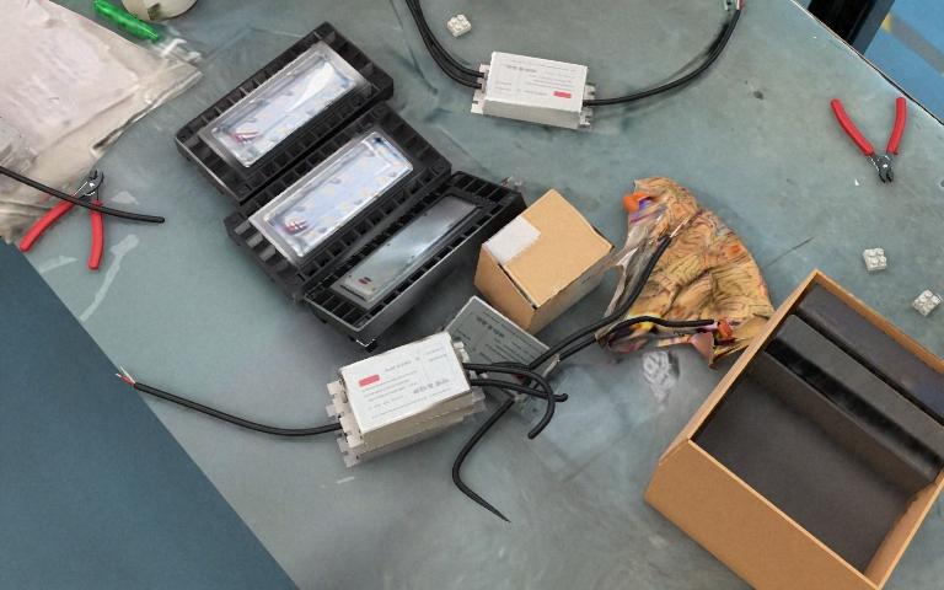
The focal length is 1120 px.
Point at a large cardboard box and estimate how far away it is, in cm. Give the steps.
Position in the image: (773, 483)
Edges: (724, 376), (918, 528)
Size in pixels = √((918 - 724)² + (528 - 376)²) = 246 px
True size ≈ 21.8 cm
Depth = focal length · true size / size in pixels = 1120 · 21.8 / 246 = 99.3 cm
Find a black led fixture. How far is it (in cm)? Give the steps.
Position in the image: (330, 91)
Edges: (201, 174), (364, 54)
Size in pixels = √((364 - 201)² + (174 - 54)²) = 202 px
True size ≈ 26.2 cm
Depth = focal length · true size / size in pixels = 1120 · 26.2 / 202 = 145.3 cm
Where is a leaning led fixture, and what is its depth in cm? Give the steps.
Position in the image: (416, 272)
Edges: (332, 328), (506, 186)
Size in pixels = √((506 - 332)² + (328 - 186)²) = 225 px
True size ≈ 26.3 cm
Depth = focal length · true size / size in pixels = 1120 · 26.3 / 225 = 130.9 cm
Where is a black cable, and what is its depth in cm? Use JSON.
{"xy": [724, 42], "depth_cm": 148.3}
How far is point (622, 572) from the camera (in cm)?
120.0
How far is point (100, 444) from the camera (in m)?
2.091
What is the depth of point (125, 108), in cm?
141.2
